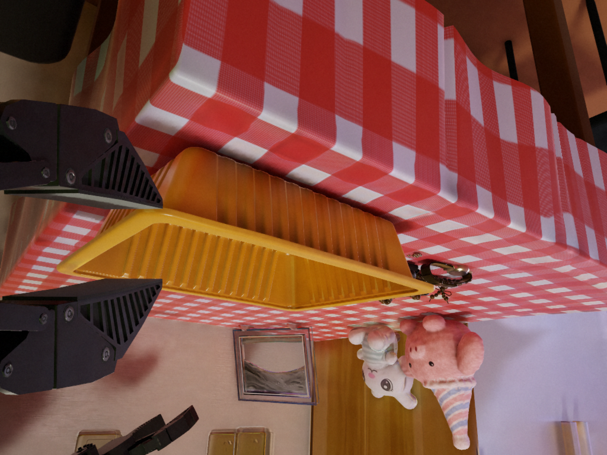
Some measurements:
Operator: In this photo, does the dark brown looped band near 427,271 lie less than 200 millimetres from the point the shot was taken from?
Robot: no
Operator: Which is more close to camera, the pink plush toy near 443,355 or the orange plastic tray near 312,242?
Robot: orange plastic tray
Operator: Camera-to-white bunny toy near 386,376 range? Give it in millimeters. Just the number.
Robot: 937
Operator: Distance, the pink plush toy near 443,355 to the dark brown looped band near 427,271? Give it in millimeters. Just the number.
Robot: 356
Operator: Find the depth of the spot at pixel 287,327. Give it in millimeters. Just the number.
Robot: 1019
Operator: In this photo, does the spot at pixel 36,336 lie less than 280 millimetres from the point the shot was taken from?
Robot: yes
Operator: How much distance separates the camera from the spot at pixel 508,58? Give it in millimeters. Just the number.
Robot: 1161
